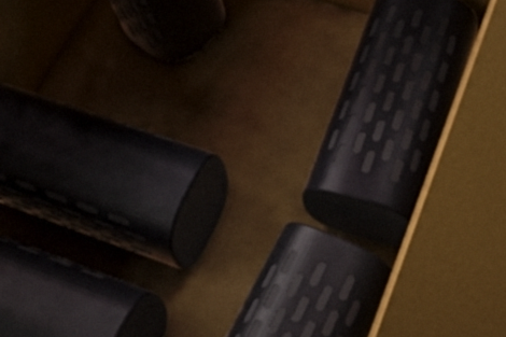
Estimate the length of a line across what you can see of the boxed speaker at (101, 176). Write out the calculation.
True span: about 9.5 cm
Edge pixels: (83, 232), (120, 121)
Span in the image = sqrt((120 - 83)^2 + (232 - 121)^2) = 117 px
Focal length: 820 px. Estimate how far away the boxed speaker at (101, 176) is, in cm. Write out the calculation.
Distance from the camera = focal length * true span / span in the image = 820 * 9.5 / 117 = 66.6 cm
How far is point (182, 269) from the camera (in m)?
0.689
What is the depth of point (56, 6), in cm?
77.4
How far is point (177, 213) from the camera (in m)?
0.612
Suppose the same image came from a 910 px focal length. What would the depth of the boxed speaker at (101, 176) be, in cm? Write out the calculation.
Distance from the camera = focal length * true span / span in the image = 910 * 9.5 / 117 = 73.9 cm
